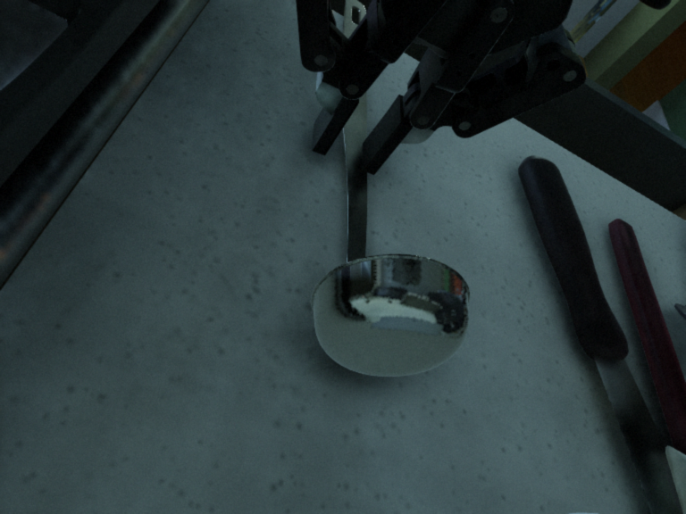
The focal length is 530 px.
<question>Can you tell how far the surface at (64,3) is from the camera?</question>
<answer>About 0.184m.</answer>
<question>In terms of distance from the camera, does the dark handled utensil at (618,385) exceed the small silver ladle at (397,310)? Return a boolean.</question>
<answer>True</answer>
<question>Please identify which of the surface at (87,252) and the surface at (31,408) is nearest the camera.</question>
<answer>The surface at (31,408).</answer>
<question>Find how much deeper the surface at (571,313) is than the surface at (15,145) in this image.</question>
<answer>About 0.133m.</answer>
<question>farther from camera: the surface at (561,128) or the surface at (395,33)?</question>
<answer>The surface at (561,128).</answer>
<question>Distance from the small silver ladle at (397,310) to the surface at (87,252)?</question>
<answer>About 0.109m.</answer>
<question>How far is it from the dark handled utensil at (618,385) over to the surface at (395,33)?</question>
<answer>About 0.203m.</answer>
